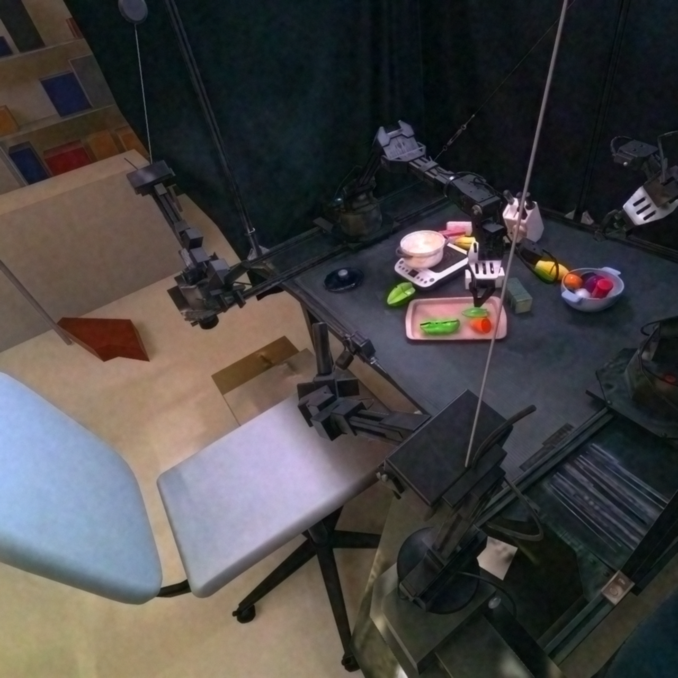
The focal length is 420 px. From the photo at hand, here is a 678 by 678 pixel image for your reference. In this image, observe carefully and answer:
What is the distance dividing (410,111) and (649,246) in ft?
2.77

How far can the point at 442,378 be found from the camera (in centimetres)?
87.1

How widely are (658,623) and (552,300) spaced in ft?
2.29

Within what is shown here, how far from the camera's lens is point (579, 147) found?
108.4 centimetres

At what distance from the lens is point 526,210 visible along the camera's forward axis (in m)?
1.07

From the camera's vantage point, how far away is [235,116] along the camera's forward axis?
112.5 cm

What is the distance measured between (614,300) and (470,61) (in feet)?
2.74

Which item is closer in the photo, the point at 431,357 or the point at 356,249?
the point at 431,357

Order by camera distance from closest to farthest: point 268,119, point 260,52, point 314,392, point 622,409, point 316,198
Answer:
1. point 314,392
2. point 622,409
3. point 260,52
4. point 268,119
5. point 316,198

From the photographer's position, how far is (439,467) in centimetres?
30.8

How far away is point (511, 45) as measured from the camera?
110.6cm

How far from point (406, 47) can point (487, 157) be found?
419 millimetres

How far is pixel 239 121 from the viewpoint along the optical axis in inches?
44.73

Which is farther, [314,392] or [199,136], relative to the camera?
[199,136]

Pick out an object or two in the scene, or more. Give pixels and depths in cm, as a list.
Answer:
- dark round kitchenware (349, 279): 117.5 cm
- round container (593, 303): 89.3 cm

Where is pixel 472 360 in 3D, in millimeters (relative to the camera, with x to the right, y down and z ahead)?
(286, 46, 892)

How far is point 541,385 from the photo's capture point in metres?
0.81

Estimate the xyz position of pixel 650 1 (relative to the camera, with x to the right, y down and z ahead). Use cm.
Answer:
(62.0, -67.1, 83.1)
